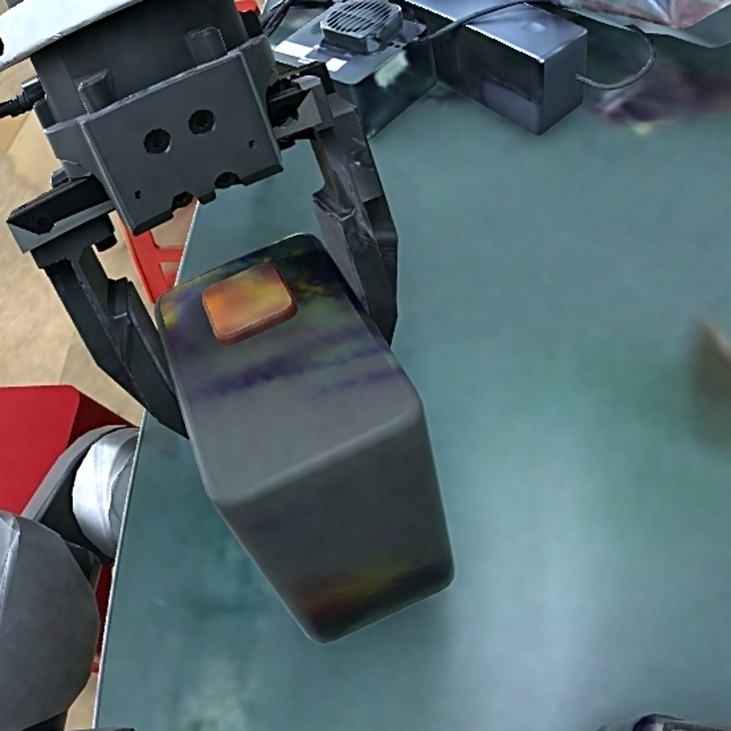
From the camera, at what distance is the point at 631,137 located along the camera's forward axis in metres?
0.400

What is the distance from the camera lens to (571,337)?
0.336m

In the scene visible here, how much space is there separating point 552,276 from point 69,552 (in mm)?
316

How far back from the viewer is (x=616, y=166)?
38.9 centimetres

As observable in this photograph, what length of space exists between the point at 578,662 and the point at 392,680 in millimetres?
77

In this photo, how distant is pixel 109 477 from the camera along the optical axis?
0.415 metres

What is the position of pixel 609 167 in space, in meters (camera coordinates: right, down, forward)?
(0.138, -0.119, 0.389)

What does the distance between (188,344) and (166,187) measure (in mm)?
61

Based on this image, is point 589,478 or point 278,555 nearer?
point 278,555

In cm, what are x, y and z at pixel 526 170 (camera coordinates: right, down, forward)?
(9.1, -11.5, 39.7)

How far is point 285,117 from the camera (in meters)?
0.165

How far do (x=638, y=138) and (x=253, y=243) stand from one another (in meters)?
0.236

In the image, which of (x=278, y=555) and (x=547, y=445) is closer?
(x=278, y=555)

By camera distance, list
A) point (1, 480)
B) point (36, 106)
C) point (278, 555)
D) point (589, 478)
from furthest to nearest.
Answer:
point (1, 480), point (589, 478), point (278, 555), point (36, 106)

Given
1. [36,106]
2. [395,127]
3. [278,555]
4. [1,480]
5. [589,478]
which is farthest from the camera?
[1,480]

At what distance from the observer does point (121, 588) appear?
0.312m

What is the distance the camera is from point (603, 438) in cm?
30.7

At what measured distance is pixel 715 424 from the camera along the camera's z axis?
0.301 meters

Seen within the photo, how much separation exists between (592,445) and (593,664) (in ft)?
0.319

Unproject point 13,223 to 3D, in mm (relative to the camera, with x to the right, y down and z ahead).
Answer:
(-79, -35, 149)

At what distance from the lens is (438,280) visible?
367 mm

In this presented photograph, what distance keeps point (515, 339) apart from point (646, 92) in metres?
0.216
